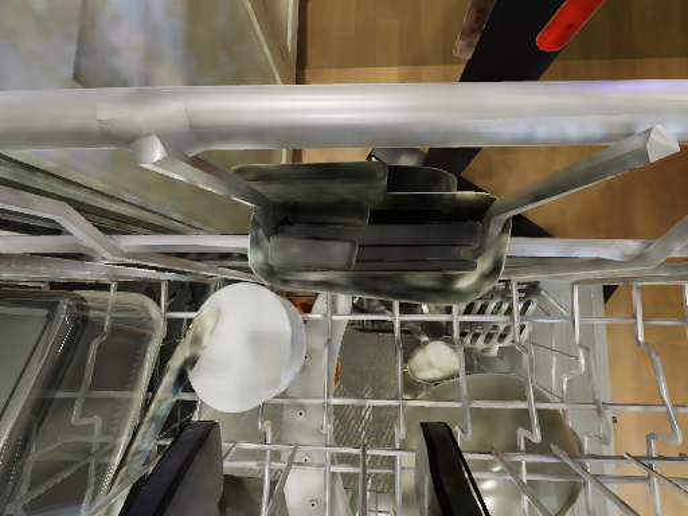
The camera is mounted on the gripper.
[request] The spot at pixel <411, 337>: more than 30cm from the lens or not?
[reply] Yes.
[request] Could you estimate how much farther the spot at pixel <324, 301> is from the camera than the small white ramekin at <251, 317>? In cm, please. Answer in a sentence.
[reply] My estimate is 6.0cm.
[request] I'm wondering how far the dishwasher rack at <368, 235> is from the small white ramekin at <251, 317>. In cm, please. Tell me briefly.
[reply] Close to 13.3cm.
